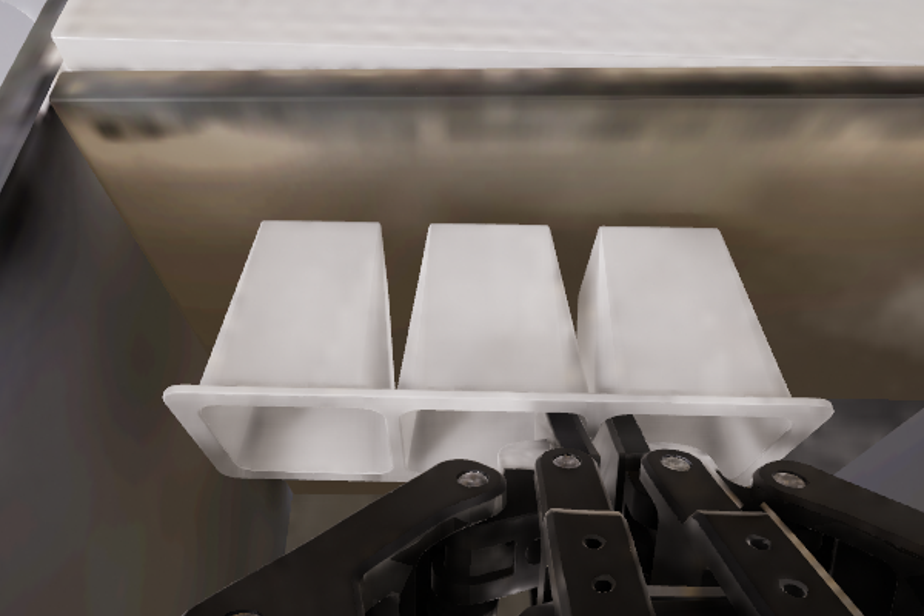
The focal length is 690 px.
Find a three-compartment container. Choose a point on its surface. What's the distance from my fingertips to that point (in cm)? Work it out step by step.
Where the fingertips would meet: at (573, 420), depth ≈ 16.9 cm
Three-compartment container: at (715, 385), depth ≈ 14.3 cm
Ahead = object depth - fingertip depth = 14.3 - 16.9 = -2.6 cm
Right of the fingertips ≈ 2.5 cm
Down from the fingertips ≈ -1.1 cm
Total distance = √(ahead² + right² + down²) = √((-2.6)² + 2.5² + (-1.1)²) = 3.8 cm
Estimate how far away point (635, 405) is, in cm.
13.7
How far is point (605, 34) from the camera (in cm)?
15.6
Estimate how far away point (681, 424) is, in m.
0.18
